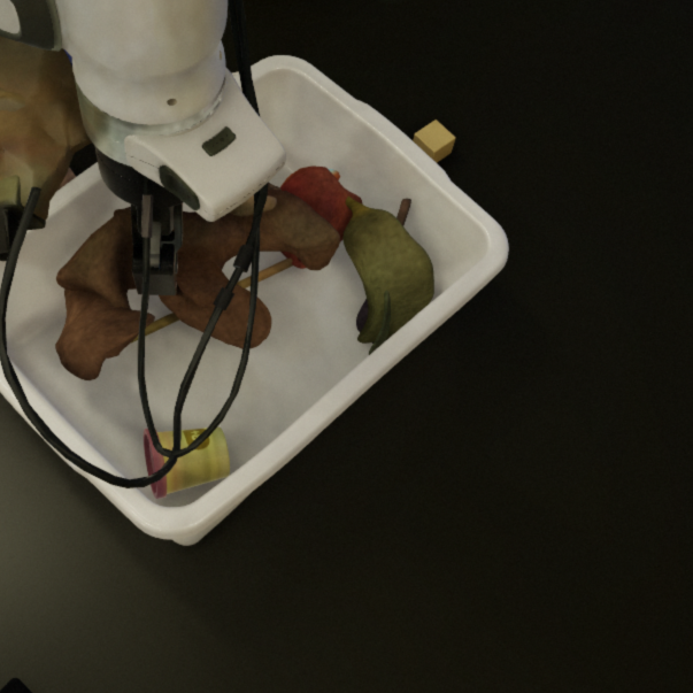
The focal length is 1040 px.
Q1. Check whether the spot at (260, 43) lies at a greater depth than the spot at (4, 539).
A1. Yep

Q2. Which has the larger distance to the camera, the spot at (405, 620) or the spot at (208, 137)?
A2. spot at (405, 620)

Q3. Find the real distance, not the image one, between the spot at (208, 137) and the spot at (449, 377). (in inches)
A3. 13.3

Q4. What distance separates the spot at (613, 122) from the camera (inches)?
A4. 39.7

